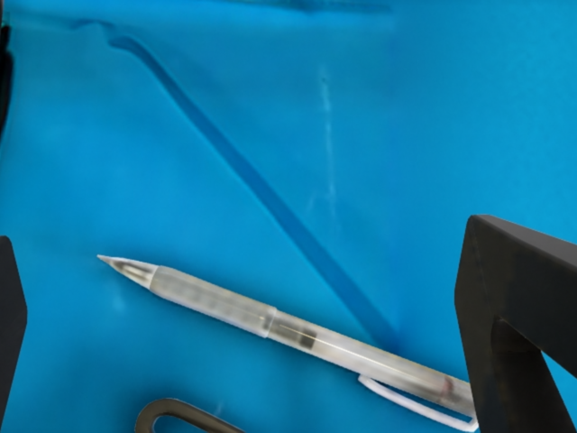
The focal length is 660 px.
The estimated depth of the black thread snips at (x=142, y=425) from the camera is 201 mm.
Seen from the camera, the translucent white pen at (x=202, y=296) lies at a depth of 209 mm.
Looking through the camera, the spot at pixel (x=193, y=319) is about 218 mm away.
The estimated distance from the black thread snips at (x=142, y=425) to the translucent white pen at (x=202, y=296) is 43 mm.
